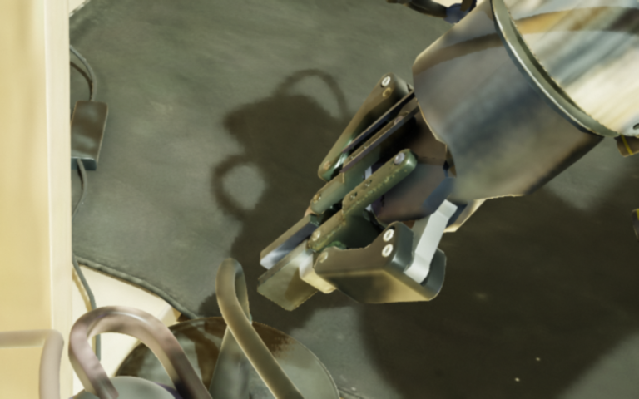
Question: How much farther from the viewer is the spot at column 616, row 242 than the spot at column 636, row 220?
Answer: Roughly 30.4 centimeters

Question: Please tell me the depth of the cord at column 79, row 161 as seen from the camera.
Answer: Roughly 80.8 centimeters

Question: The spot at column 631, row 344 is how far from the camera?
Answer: Roughly 77.7 centimeters

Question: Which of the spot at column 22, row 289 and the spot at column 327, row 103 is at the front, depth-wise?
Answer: The spot at column 22, row 289

